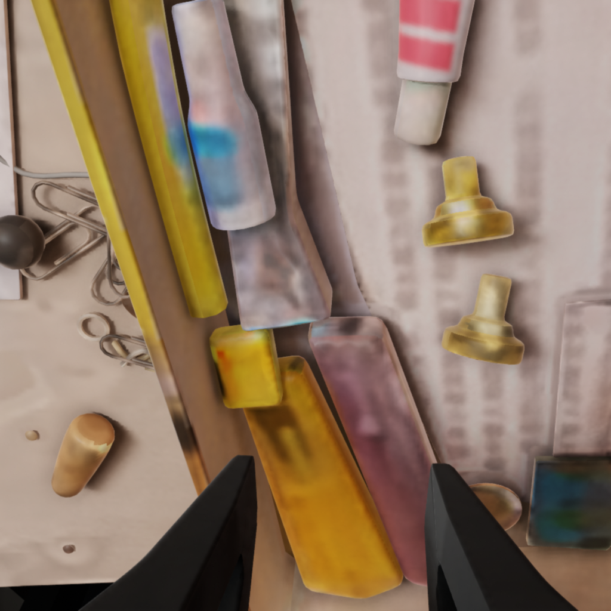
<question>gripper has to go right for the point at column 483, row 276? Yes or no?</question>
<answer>Yes</answer>
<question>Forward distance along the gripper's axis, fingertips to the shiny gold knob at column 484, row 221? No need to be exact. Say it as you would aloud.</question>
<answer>Four centimetres</answer>
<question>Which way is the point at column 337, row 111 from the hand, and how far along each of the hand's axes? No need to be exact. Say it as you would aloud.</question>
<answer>Zero centimetres left, four centimetres up and six centimetres forward</answer>
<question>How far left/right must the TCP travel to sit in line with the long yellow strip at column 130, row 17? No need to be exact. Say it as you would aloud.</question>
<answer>Four centimetres left</answer>
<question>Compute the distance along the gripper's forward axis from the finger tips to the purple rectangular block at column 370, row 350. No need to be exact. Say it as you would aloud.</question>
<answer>Five centimetres</answer>
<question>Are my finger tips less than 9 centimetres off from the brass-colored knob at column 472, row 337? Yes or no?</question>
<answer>Yes</answer>
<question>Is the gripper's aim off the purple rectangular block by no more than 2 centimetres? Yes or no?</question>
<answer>Yes</answer>
